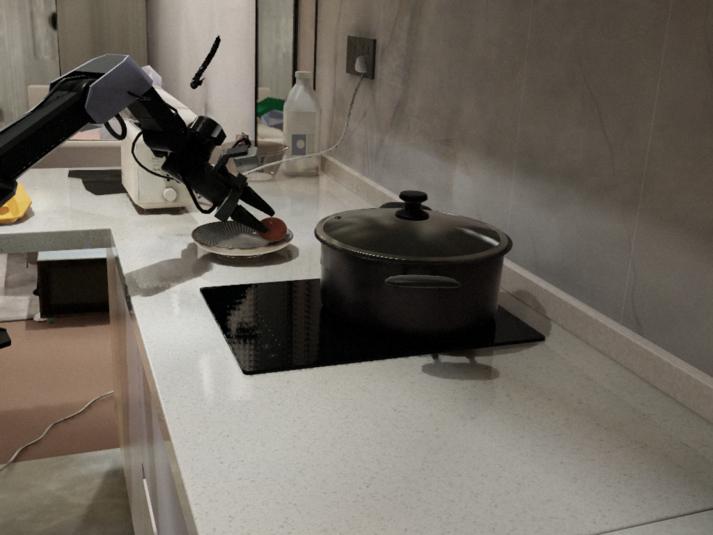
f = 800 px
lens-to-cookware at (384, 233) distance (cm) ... 108.9
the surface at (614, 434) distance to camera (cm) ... 87.0
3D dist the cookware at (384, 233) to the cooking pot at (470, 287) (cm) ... 13.7
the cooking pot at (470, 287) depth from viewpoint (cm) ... 106.5
